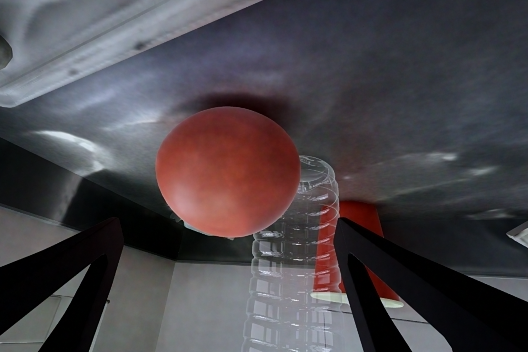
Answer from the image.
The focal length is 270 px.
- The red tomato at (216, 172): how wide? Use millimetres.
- About 70 mm
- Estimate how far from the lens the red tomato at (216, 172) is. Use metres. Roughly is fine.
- About 0.12 m
